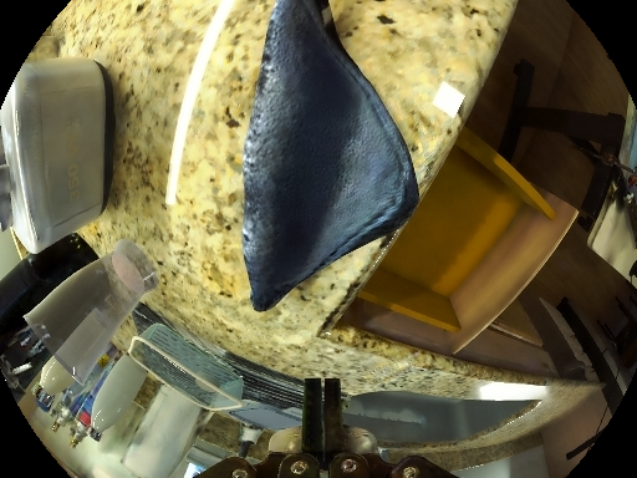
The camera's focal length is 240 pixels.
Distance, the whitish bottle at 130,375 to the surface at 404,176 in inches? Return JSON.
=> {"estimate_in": 26.0}
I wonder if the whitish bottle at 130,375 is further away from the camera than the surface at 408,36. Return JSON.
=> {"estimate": true}
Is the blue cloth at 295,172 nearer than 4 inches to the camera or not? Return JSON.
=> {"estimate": false}
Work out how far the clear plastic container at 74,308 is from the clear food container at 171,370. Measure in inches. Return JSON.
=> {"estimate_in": 11.2}
